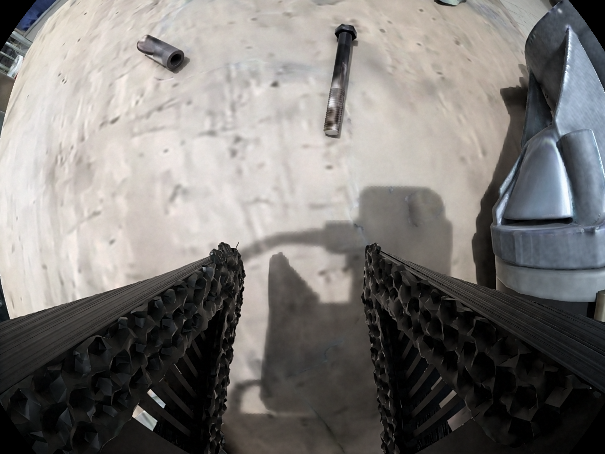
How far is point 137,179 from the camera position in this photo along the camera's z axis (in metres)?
0.112

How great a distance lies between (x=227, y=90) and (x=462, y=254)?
0.521ft

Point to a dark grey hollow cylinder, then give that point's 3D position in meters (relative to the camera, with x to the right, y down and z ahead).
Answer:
(156, 48), at (-0.089, -0.109, 0.100)

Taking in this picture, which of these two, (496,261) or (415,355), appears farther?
(496,261)

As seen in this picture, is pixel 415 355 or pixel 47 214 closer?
pixel 415 355

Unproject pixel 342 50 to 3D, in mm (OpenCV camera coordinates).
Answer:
(21, -95, 104)

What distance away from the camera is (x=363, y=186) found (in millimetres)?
113

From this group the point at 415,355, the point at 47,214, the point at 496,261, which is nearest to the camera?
the point at 415,355

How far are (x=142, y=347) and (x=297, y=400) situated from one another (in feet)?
0.393

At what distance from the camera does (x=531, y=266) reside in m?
0.061

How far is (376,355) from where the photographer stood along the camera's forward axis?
0.061m

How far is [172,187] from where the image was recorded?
11.3cm

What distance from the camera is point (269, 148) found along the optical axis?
11.3 centimetres

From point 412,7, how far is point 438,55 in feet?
0.168

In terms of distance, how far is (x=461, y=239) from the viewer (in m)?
0.113

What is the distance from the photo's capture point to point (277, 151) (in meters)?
0.113

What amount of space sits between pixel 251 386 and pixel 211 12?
243 millimetres

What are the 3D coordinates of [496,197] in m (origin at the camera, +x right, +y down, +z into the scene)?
(0.120, -0.018, 0.114)
